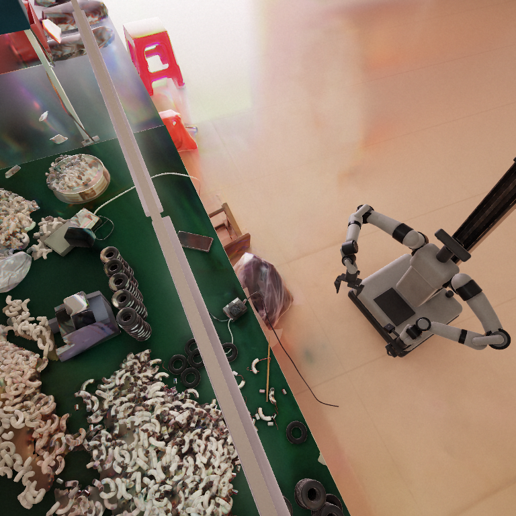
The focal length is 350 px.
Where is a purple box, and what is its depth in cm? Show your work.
Location: (91, 316)
Opposite edges: (60, 331), (111, 307)
Size in pixels = √((111 - 60)² + (331 - 307)²) = 56 px
Physical size ≈ 20.4 cm
Distance = focal length · physical size / size in pixels = 350 · 20.4 / 56 = 127.5 cm
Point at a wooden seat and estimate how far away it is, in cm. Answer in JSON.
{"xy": [234, 249], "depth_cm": 236.8}
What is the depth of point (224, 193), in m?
2.749
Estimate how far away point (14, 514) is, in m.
1.097
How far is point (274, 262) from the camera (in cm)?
243.3
